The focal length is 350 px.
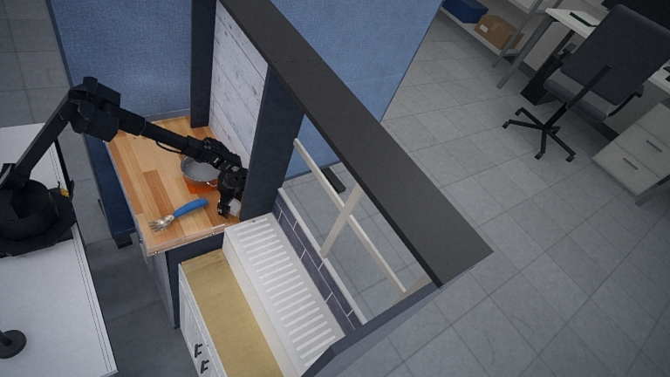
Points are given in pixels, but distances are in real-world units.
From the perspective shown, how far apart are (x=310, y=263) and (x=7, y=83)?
1.770 metres

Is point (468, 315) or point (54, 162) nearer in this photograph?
point (54, 162)

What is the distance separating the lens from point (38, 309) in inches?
24.88

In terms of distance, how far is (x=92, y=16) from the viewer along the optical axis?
71.9cm

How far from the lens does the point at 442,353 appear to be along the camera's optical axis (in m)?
1.415

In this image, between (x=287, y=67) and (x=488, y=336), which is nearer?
(x=287, y=67)

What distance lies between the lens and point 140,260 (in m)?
1.279

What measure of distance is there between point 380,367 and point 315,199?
2.608 ft

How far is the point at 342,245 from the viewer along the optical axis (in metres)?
1.600

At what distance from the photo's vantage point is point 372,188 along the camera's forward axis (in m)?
0.435

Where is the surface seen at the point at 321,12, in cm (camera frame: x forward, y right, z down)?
(106.8, -4.1, -53.8)

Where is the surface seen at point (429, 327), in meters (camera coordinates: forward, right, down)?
(1.470, 0.399, 0.586)

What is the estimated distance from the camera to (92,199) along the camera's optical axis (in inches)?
53.95

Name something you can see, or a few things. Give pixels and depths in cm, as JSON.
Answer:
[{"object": "fork", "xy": [182, 210], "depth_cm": 82.0}]

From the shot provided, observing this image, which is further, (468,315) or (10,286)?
(468,315)

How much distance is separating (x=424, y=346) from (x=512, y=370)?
40.6 cm

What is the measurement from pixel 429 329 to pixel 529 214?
3.886 feet

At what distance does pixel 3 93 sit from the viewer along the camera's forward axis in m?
1.557
